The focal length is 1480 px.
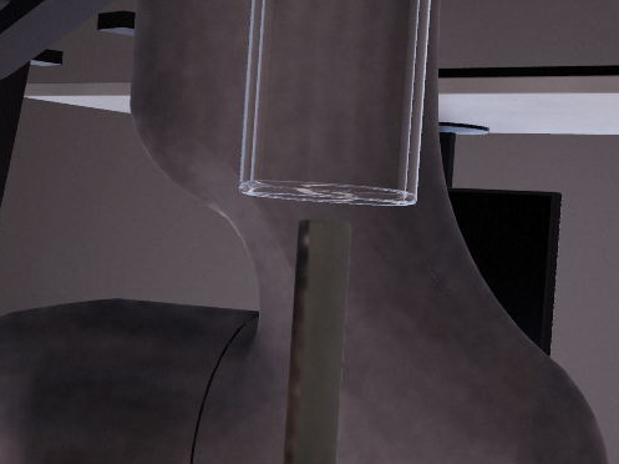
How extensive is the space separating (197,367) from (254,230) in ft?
0.181

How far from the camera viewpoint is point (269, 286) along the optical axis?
19.25 inches

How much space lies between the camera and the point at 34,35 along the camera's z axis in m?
0.222

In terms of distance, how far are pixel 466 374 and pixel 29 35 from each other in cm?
28.3

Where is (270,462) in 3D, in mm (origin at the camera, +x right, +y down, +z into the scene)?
(-13, 75, 483)

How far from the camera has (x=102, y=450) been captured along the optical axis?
19.96 inches

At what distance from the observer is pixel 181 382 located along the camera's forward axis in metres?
0.506

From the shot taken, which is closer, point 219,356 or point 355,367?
point 355,367

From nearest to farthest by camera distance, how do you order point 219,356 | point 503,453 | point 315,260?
point 315,260 → point 503,453 → point 219,356

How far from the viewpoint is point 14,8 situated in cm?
21.3

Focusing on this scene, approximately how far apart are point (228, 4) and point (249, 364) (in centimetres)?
12.0

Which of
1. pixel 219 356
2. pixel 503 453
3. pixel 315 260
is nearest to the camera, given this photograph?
pixel 315 260

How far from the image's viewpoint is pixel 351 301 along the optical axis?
1.574 feet

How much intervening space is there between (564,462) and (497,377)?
0.035 meters

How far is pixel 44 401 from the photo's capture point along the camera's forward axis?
520mm

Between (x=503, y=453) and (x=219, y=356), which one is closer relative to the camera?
(x=503, y=453)

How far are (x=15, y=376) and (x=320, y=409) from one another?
39.6 cm

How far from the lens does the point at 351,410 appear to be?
0.473 meters

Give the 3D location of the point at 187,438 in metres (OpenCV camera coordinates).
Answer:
(-0.041, 0.069, 0.496)

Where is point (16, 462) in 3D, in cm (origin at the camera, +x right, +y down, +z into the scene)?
(-10.3, 8.1, 52.1)

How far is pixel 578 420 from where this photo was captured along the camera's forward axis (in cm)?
48.7
